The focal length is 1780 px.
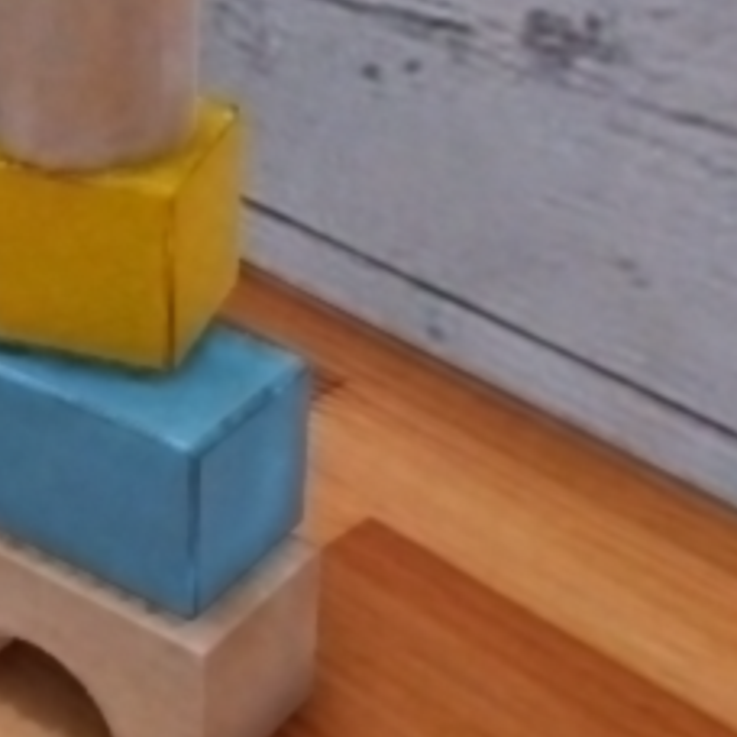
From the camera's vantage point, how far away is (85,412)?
236mm

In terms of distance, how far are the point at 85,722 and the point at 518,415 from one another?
115 mm

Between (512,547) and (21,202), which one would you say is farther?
(512,547)

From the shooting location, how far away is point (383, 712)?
10.84 inches

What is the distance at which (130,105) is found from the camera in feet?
0.74

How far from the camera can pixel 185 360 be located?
24.7 centimetres

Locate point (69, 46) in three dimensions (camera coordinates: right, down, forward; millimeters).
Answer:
(-37, -40, 218)

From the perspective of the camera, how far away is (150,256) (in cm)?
23.2

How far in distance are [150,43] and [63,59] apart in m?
0.01

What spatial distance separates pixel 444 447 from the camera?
33.6cm

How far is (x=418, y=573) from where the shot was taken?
304 mm

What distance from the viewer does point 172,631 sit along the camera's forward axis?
0.798 ft

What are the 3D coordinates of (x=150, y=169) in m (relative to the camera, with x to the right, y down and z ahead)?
(-0.028, -0.026, 0.230)

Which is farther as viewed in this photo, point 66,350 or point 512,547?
point 512,547

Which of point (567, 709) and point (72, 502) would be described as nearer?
point (72, 502)

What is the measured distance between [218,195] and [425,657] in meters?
0.09
